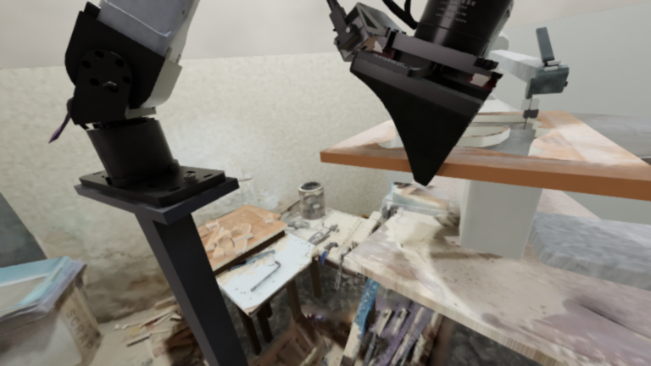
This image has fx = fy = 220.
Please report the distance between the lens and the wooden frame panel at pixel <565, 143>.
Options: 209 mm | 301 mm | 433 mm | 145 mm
209 mm
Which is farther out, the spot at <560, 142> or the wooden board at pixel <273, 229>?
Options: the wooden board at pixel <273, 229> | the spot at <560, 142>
the wooden board at pixel <273, 229>
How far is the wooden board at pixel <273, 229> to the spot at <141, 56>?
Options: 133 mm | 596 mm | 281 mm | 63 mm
596 mm
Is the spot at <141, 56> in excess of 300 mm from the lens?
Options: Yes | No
No
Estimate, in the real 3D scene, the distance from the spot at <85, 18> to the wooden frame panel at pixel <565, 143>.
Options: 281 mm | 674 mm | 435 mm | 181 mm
435 mm
